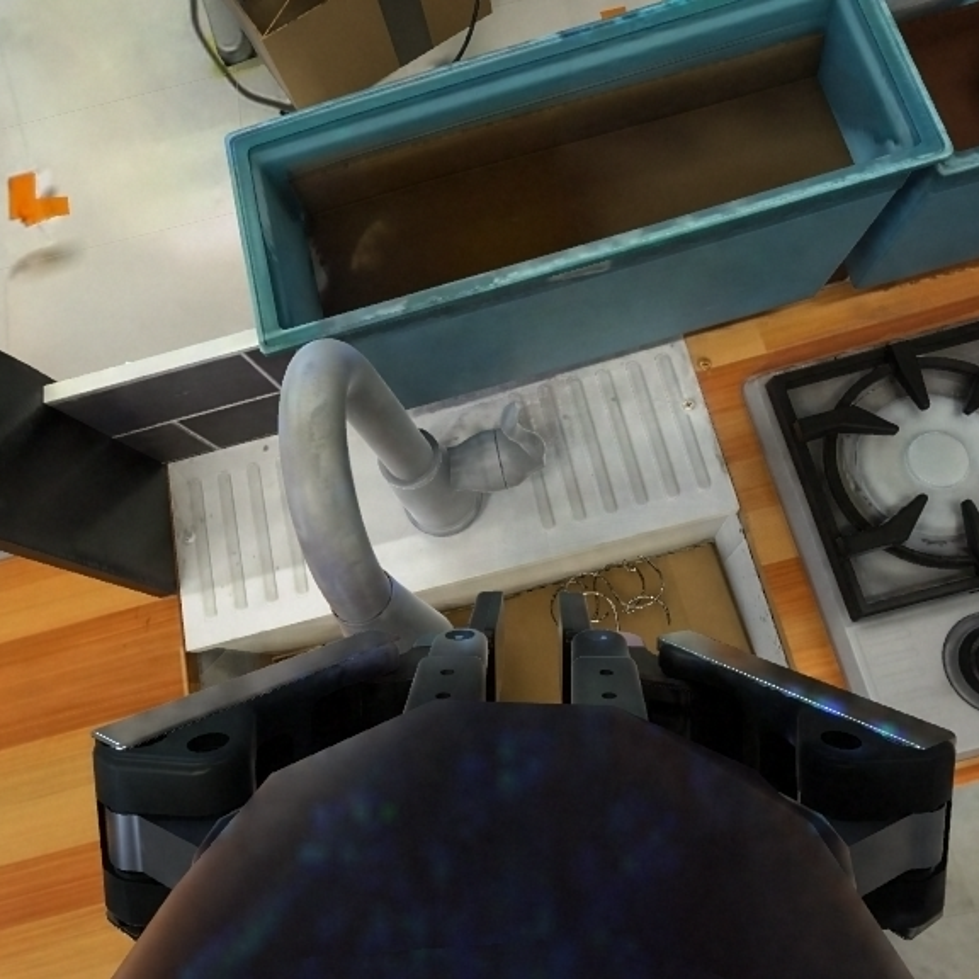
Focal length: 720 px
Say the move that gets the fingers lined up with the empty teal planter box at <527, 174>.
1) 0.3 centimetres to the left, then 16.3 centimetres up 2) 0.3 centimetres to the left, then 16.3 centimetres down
1
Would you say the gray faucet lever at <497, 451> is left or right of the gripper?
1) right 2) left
2
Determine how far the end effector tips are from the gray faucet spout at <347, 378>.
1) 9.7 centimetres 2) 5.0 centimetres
1
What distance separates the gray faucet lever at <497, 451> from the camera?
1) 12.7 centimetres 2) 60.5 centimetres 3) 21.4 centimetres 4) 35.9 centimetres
4
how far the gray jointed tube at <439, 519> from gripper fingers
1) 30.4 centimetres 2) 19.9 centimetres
2
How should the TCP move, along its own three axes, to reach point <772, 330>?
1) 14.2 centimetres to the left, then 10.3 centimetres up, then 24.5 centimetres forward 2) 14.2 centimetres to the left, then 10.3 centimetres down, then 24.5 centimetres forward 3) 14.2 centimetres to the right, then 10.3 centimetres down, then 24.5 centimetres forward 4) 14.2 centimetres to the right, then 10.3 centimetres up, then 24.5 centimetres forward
4
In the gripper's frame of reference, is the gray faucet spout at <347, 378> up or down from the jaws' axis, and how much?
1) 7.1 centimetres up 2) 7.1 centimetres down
1
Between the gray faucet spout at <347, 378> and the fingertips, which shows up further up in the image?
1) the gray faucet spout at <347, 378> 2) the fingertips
1
